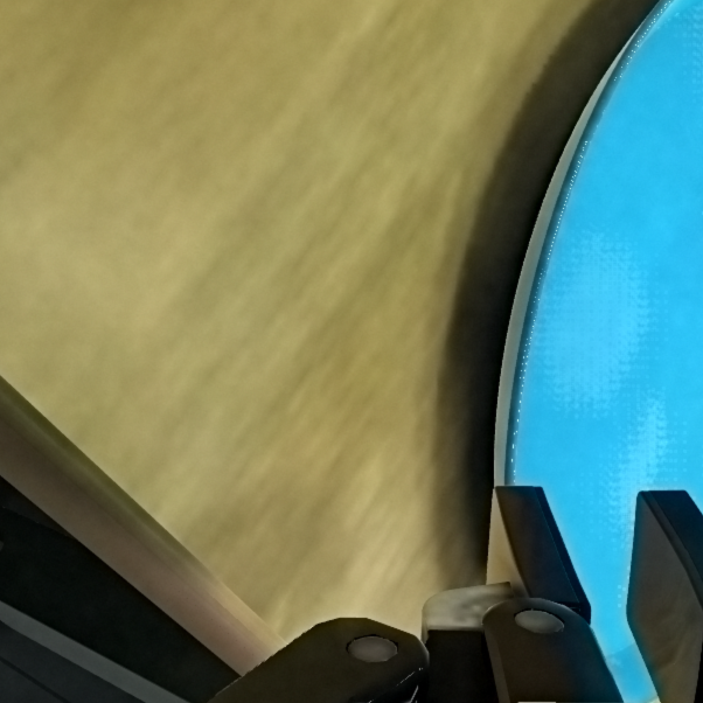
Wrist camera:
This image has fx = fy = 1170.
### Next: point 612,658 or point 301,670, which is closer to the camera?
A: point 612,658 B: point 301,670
B

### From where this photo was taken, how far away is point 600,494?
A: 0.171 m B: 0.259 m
B

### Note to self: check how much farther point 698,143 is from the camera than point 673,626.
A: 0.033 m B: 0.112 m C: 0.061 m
B

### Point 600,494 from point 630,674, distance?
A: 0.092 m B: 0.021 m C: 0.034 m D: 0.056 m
D

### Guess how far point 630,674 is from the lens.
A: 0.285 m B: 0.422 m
A

